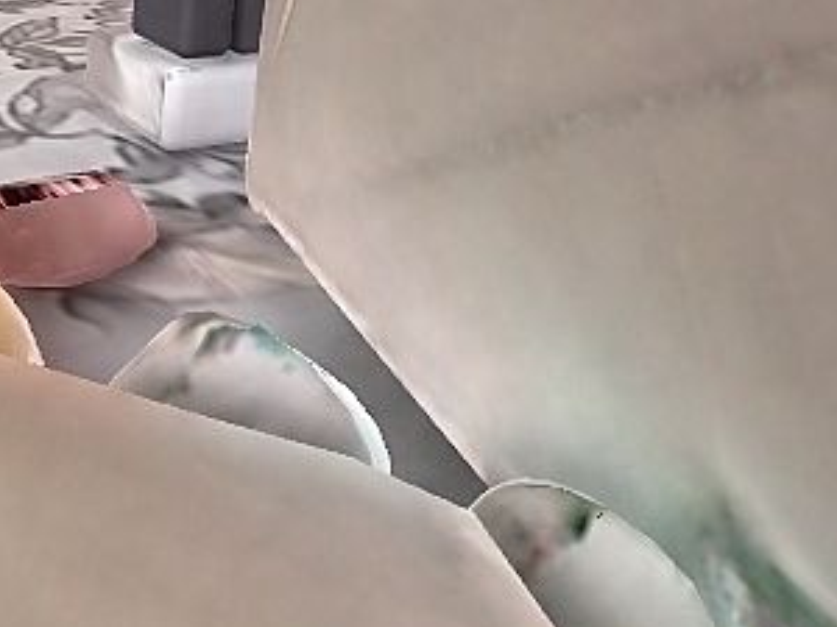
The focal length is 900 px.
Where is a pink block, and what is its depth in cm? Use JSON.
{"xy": [32, 215], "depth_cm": 16.8}
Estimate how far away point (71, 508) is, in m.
0.059
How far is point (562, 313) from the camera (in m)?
0.115
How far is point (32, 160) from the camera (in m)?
0.257
